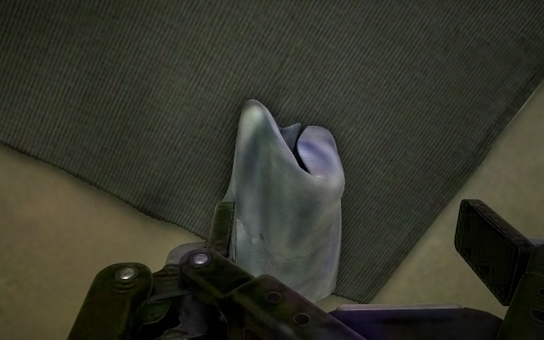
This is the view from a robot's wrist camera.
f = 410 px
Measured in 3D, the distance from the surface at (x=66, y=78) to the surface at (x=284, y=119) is 15.8 cm.
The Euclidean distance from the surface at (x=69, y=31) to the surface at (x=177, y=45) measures 7.3 cm.
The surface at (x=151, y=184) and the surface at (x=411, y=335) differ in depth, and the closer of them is the surface at (x=411, y=335).
